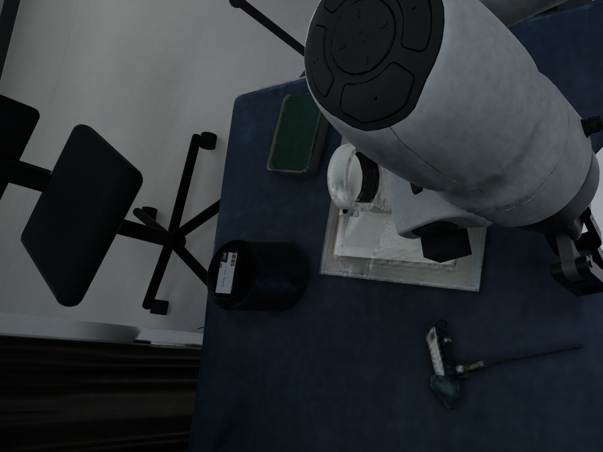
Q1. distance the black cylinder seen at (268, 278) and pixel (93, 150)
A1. 44.9 in or so.

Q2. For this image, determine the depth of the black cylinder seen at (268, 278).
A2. 24.4 in.

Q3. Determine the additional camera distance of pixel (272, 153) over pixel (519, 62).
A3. 19.2 in.

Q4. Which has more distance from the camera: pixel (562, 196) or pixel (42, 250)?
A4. It would be pixel (42, 250).

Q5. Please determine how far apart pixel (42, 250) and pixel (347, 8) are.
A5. Straight line: 63.3 in.

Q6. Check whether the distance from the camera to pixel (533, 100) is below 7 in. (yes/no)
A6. no

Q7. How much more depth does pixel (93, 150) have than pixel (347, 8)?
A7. My estimate is 52.7 in.

